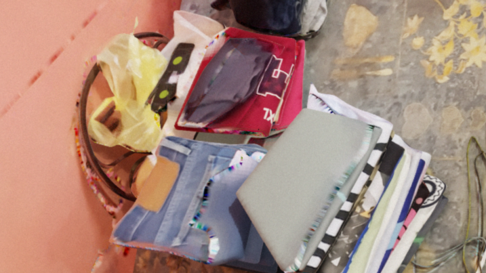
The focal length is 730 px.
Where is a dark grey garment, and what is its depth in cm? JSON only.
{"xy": [219, 77], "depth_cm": 139.3}
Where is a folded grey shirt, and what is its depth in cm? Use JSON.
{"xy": [318, 174], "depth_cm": 107.5}
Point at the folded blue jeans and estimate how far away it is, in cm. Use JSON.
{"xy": [175, 207], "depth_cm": 120.6}
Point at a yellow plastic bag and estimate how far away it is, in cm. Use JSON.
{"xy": [131, 112], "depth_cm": 147.0}
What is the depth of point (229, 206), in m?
1.188
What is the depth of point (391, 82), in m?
1.356
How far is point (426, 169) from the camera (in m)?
1.238
